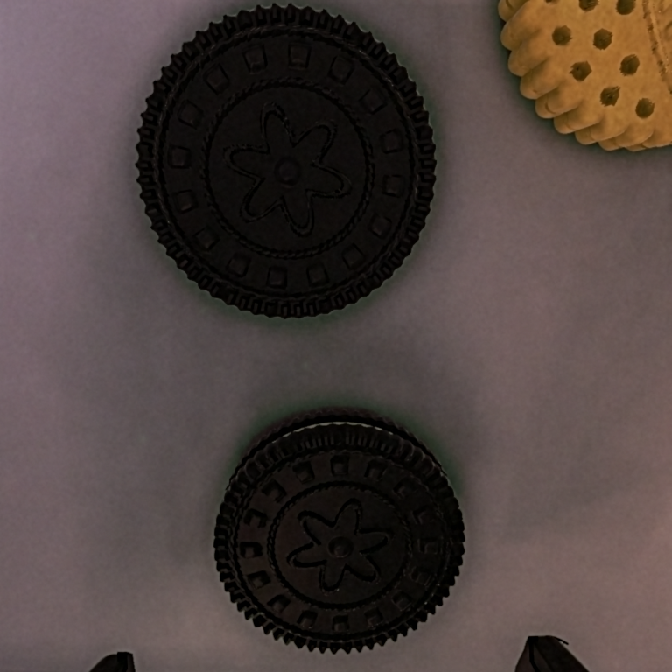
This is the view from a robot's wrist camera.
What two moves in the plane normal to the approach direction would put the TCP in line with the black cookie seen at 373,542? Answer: Right 0.8 centimeters / up 1.5 centimeters
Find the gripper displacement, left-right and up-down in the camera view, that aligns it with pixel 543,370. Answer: Right 4.4 centimeters / up 4.4 centimeters
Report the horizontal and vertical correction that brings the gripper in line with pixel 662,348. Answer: Right 6.8 centimeters / up 4.9 centimeters
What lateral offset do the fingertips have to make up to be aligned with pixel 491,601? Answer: Right 3.7 centimeters
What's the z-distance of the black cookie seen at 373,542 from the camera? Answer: 9.7 centimeters
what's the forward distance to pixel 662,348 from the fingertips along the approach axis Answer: 3.2 centimeters
